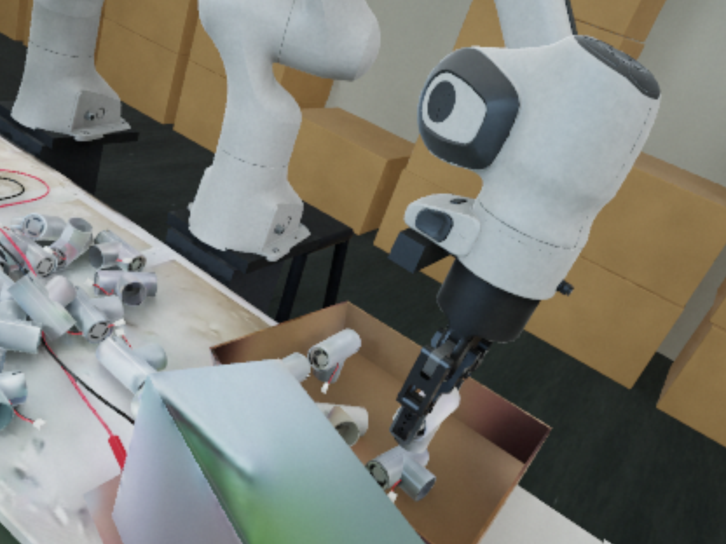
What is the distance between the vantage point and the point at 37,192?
100.5 cm

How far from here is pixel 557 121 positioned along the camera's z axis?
18.73 inches

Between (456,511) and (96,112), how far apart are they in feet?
3.176

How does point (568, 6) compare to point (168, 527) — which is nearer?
point (168, 527)

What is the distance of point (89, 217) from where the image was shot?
0.995m

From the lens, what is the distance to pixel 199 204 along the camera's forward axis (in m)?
1.038

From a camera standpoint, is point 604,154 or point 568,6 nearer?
point 604,154

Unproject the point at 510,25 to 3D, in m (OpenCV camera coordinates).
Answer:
(0.134, -0.226, 0.642)

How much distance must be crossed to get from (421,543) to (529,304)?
202mm

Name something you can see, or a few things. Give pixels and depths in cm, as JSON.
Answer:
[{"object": "grey housing", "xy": [124, 255], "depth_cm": 88.0}]

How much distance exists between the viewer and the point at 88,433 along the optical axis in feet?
2.057

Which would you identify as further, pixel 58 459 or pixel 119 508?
pixel 58 459

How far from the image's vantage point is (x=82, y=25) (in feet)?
3.726

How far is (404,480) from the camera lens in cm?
69.7

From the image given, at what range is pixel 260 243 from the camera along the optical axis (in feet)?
3.393

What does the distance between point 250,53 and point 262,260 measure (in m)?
0.304

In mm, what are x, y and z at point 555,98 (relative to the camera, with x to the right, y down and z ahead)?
(130, -118, 477)

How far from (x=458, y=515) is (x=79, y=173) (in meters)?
0.957
